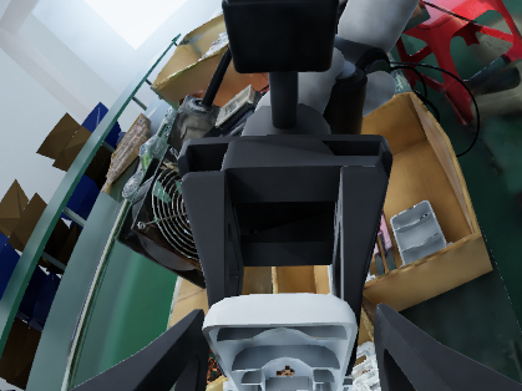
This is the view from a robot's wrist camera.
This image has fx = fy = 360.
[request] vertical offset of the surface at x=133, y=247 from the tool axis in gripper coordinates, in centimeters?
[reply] 10 centimeters down
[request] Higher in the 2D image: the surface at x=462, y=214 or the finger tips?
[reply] The surface at x=462, y=214
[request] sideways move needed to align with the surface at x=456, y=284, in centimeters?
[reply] 13 centimeters to the right
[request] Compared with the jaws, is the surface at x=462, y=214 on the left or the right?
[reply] Right
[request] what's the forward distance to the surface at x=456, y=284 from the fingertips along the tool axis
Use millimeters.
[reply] 135 millimeters
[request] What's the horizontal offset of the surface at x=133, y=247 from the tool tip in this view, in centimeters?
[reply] 16 centimeters to the left
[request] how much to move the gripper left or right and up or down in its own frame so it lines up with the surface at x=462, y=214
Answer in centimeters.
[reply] 16 centimeters to the right, 6 centimeters down
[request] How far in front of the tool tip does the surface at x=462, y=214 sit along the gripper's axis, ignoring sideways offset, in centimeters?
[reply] 19 centimeters
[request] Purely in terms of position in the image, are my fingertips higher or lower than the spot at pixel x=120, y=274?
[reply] Lower
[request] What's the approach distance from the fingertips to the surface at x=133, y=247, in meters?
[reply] 0.22 meters
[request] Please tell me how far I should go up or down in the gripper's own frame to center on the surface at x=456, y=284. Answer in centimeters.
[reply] 9 centimeters down
